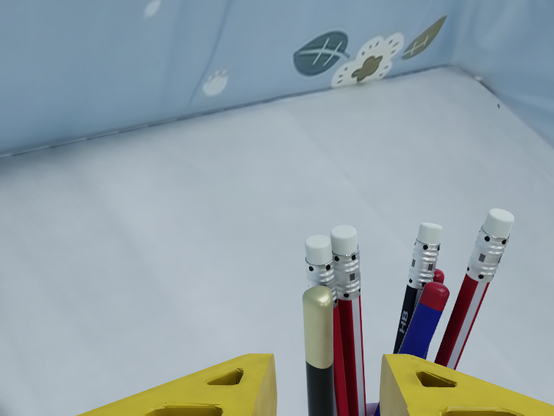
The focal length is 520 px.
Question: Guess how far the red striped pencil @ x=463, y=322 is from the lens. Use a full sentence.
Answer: The distance between the lens and the red striped pencil @ x=463, y=322 is 14.3 centimetres.

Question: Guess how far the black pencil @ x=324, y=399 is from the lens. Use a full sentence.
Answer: The distance between the lens and the black pencil @ x=324, y=399 is 13.1 centimetres.

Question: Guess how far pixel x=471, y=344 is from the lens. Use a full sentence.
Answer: The distance between the lens and pixel x=471, y=344 is 34.4 centimetres.

